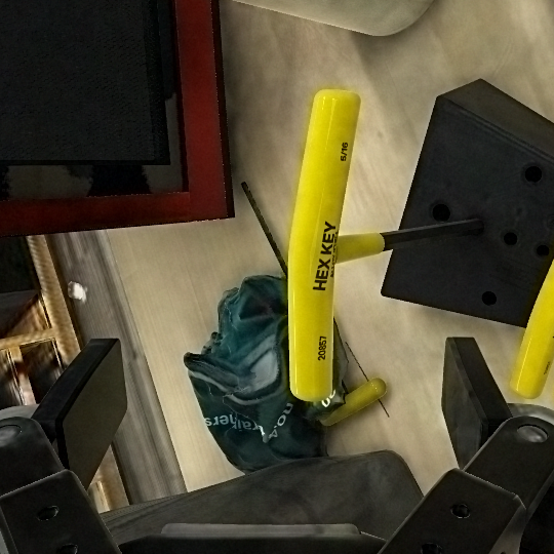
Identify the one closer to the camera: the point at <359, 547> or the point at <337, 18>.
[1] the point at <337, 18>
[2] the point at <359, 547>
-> 2
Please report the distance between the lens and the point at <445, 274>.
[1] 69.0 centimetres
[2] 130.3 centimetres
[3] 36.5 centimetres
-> 3
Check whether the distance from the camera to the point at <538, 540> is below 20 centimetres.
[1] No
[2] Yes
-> 2
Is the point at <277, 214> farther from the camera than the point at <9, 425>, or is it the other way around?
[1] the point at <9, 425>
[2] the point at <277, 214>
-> 2
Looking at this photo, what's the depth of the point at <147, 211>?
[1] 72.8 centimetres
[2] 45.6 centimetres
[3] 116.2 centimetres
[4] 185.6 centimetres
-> 2
